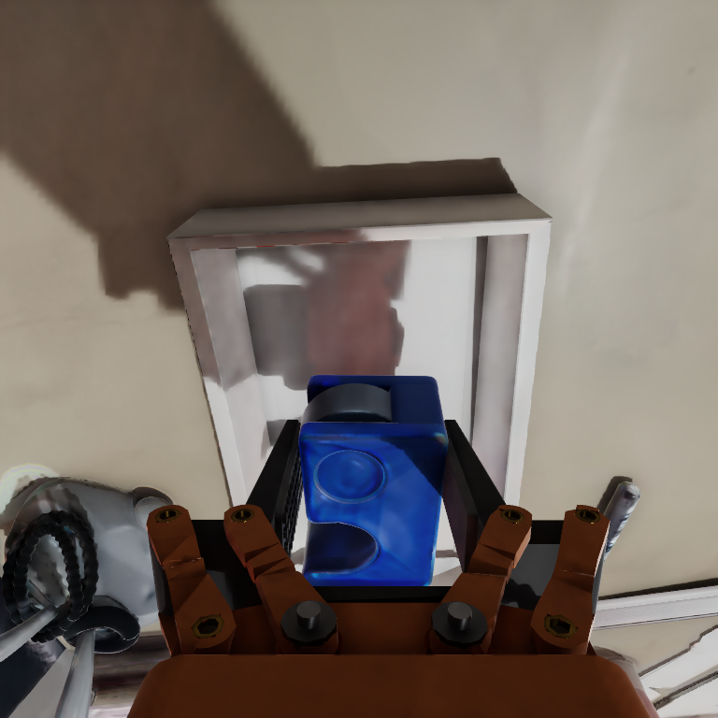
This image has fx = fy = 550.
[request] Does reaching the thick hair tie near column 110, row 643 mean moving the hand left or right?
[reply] left
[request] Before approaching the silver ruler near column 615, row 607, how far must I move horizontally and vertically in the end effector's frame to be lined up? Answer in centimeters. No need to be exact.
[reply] right: 16; down: 16
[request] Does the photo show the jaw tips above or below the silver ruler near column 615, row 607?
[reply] Above
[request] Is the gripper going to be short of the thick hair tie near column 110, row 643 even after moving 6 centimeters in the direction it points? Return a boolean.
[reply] False
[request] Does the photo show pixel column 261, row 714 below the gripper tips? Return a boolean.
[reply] True
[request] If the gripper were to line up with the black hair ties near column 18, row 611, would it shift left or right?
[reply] left
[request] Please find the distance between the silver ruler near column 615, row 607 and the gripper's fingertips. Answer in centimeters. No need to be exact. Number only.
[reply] 24
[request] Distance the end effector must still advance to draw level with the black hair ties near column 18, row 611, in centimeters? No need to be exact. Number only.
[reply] 4
